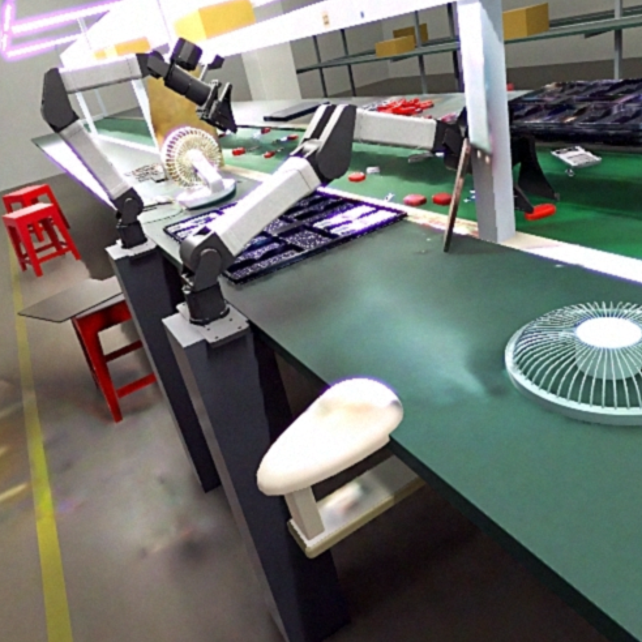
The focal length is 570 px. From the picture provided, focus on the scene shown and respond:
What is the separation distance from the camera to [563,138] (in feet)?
4.458

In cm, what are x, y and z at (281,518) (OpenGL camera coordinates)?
(-7.6, -37.4, -109.2)

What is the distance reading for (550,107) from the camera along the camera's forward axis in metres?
1.530

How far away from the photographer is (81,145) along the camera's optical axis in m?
1.315

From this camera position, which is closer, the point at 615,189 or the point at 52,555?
the point at 615,189

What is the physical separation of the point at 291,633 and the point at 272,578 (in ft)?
0.545

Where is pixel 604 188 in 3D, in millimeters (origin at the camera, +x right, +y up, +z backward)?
(539, 252, -1079)

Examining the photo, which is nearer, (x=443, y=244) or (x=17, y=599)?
(x=443, y=244)

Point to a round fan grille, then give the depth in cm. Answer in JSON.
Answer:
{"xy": [621, 345], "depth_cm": 58.4}

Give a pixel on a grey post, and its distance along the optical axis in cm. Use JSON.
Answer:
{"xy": [500, 204], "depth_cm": 93.8}

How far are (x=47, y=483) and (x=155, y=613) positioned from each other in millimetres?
779

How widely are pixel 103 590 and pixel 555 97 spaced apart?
5.968 ft

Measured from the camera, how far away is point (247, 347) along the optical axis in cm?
93.9

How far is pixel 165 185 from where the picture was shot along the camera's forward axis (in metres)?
2.112

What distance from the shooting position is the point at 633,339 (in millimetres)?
588

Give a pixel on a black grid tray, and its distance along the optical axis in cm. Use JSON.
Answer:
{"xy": [292, 236], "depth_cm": 123.9}

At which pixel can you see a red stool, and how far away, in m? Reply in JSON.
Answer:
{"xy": [103, 316], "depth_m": 2.066}

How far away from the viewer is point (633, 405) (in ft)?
1.849

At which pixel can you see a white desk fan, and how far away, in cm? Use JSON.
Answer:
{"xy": [187, 153], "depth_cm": 164.3}

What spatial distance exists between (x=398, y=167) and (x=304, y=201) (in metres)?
0.295

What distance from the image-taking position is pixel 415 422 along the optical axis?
60.9 cm

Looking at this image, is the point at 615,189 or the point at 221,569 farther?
the point at 221,569
